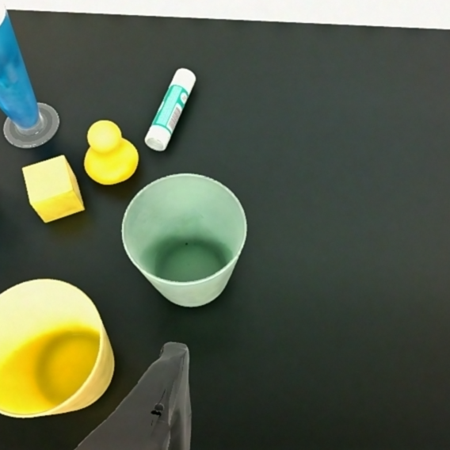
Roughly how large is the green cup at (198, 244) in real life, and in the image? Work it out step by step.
Physical size ≈ 7.9 cm
Opposite edges: (142, 189), (230, 276)
Size in the image = √((230 - 142)² + (276 - 189)²) = 124 px
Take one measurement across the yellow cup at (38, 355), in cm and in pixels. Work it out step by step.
Physical size ≈ 7.7 cm
Opposite edges: (23, 282), (51, 414)
Size in the image = √((51 - 23)² + (414 - 282)²) = 135 px
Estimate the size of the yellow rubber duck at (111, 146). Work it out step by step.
Physical size ≈ 5.1 cm
Opposite edges: (111, 121), (111, 184)
Size in the image = 184 - 121 = 63 px
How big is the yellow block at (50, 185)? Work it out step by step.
Physical size ≈ 4.8 cm
Opposite edges: (43, 160), (61, 217)
Size in the image = √((61 - 43)² + (217 - 160)²) = 60 px
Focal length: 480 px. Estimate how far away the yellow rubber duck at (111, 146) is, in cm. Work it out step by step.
Depth = focal length × physical size / size in the image = 480 × 5.1 / 63 = 38.9 cm
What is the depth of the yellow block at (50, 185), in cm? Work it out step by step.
Depth = focal length × physical size / size in the image = 480 × 4.8 / 60 = 38.4 cm
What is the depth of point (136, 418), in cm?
8.1
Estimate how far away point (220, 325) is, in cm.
34.8
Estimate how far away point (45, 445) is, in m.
0.317
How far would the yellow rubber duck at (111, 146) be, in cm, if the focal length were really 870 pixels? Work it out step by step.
Depth = focal length × physical size / size in the image = 870 × 5.1 / 63 = 70.4 cm
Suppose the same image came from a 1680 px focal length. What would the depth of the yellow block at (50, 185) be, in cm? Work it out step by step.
Depth = focal length × physical size / size in the image = 1680 × 4.8 / 60 = 134.4 cm
